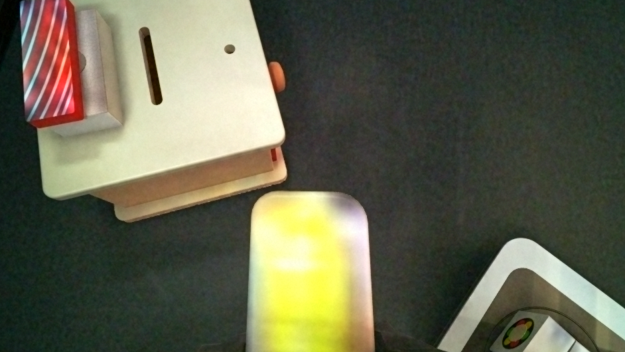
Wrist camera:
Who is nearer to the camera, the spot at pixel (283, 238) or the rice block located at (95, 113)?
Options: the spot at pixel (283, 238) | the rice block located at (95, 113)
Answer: the spot at pixel (283, 238)
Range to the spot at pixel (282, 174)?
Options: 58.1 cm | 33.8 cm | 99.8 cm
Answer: 33.8 cm
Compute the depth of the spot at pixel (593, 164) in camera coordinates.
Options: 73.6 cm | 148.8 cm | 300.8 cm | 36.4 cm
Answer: 36.4 cm
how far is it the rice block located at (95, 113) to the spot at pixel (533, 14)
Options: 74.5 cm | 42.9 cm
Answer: 42.9 cm
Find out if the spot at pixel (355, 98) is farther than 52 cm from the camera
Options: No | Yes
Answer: No
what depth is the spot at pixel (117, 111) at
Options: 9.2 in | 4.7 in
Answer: 9.2 in
